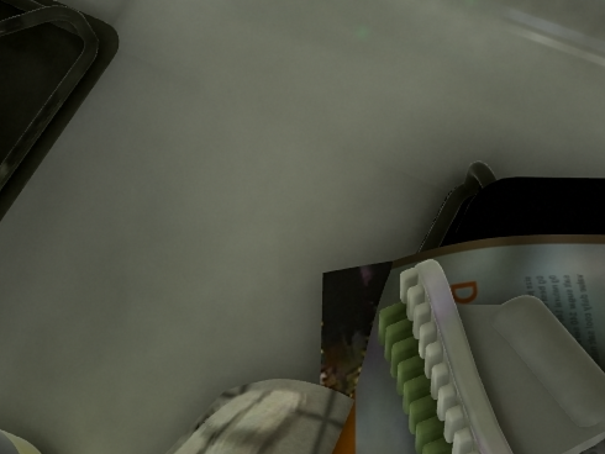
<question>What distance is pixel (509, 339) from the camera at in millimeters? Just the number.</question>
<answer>274</answer>
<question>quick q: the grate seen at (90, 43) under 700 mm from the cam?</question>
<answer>Yes.</answer>
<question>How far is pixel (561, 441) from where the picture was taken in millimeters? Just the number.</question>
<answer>257</answer>
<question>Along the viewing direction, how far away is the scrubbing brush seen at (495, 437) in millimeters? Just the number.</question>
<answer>259</answer>
